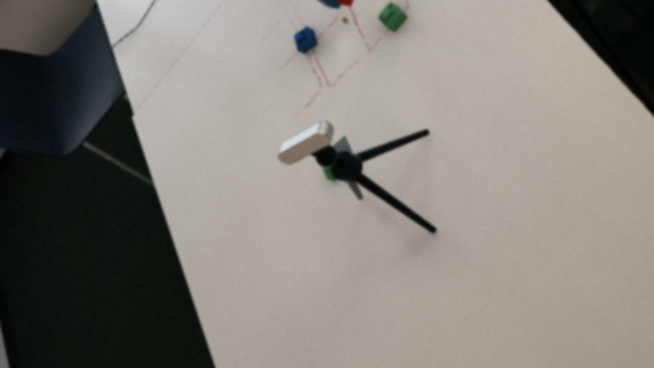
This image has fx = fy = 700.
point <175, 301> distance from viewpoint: 8.4 feet.
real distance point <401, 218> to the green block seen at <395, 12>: 1.1 feet.
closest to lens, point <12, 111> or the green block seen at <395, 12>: The green block seen at <395, 12>.
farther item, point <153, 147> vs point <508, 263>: Point <153, 147>.
